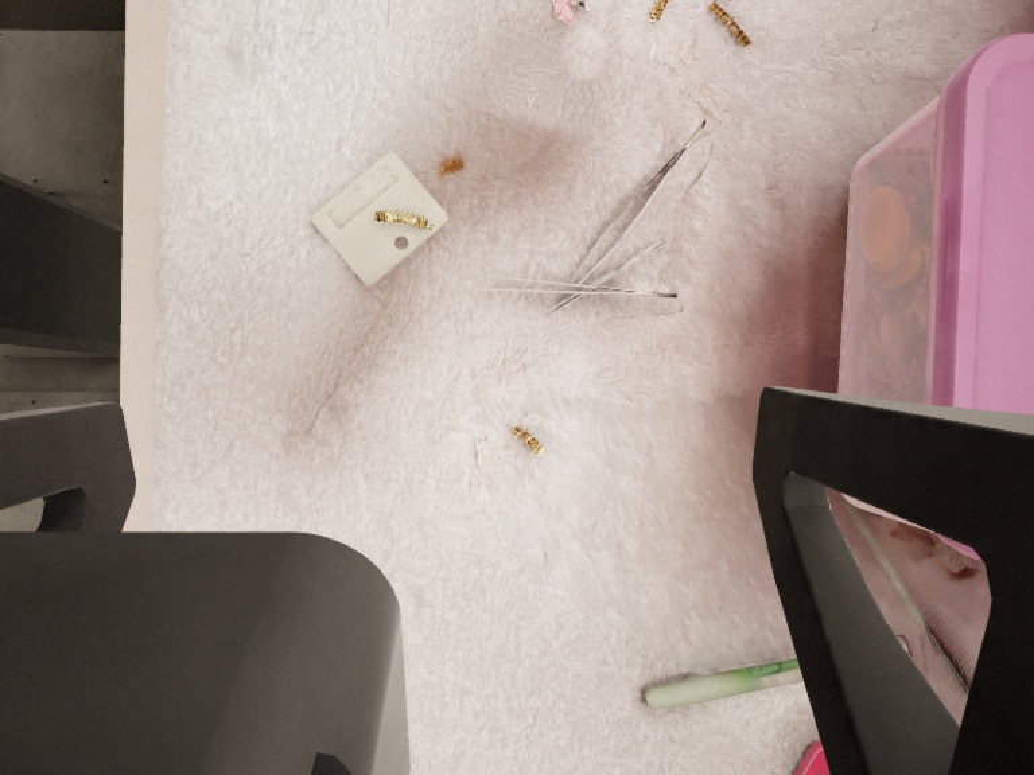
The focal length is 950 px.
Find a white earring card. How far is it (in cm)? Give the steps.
Position in the image: (350, 214)
Endpoints: (339, 253), (421, 184)
Apparent size = √((421 - 339)² + (253 - 184)²) = 107 px
Physical size ≈ 4.8 cm
Depth = focal length × physical size / apparent size = 950 × 4.8 / 107 = 42.6 cm
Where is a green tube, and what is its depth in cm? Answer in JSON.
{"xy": [757, 681], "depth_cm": 41.4}
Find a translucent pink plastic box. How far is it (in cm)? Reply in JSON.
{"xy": [889, 222], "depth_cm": 37.4}
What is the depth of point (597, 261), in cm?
42.7
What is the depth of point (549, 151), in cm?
42.7
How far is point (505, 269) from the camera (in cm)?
42.6
